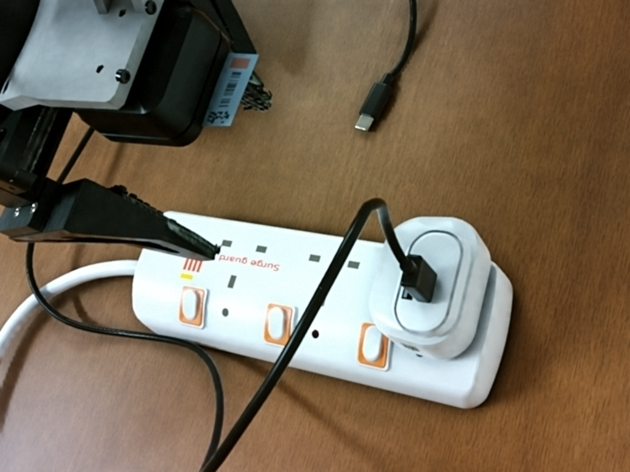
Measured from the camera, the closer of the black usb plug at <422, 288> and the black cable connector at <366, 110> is the black usb plug.
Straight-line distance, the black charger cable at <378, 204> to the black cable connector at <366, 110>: 20.3 cm.
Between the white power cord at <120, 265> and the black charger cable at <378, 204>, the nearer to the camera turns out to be the black charger cable.
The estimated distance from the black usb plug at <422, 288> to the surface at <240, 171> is 19.1 cm.
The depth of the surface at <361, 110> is 48.5 cm.
